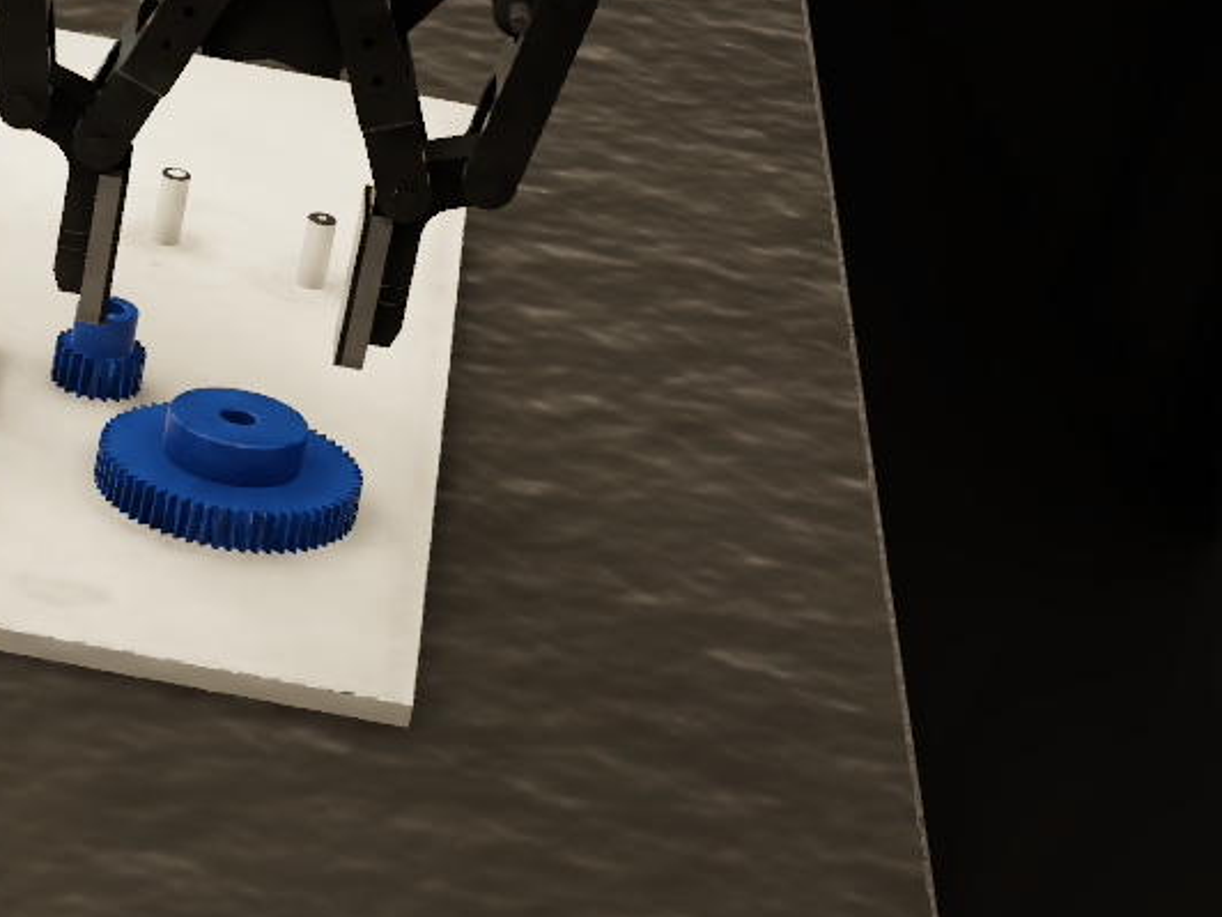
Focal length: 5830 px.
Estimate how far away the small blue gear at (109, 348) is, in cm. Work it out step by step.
Physical size ≈ 2.2 cm
Endpoints: (55, 340), (146, 355)
Size in pixels = √((146 - 55)² + (355 - 340)²) = 92 px
Distance = focal length × physical size / size in pixels = 5830 × 2.2 / 92 = 139.4 cm
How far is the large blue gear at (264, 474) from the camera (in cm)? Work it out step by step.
Physical size ≈ 6.1 cm
Endpoints: (98, 447), (360, 491)
Size in pixels = √((360 - 98)² + (491 - 447)²) = 266 px
Distance = focal length × physical size / size in pixels = 5830 × 6.1 / 266 = 133.7 cm
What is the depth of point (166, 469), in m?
1.333
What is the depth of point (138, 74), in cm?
128.1
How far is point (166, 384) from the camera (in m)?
1.405
